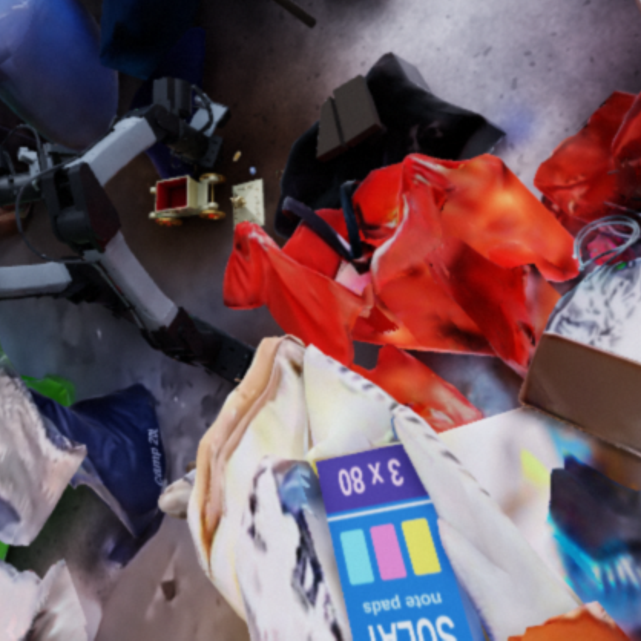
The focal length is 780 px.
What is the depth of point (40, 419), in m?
1.422
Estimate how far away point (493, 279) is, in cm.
115.9
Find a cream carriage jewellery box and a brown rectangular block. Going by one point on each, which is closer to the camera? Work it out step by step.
Cream carriage jewellery box: pixel (174, 200), depth ≈ 165.7 cm
Brown rectangular block: pixel (577, 396), depth ≈ 74.5 cm
Compare the depths: 74.5 < 165.7
Answer: brown rectangular block
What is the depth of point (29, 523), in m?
1.403
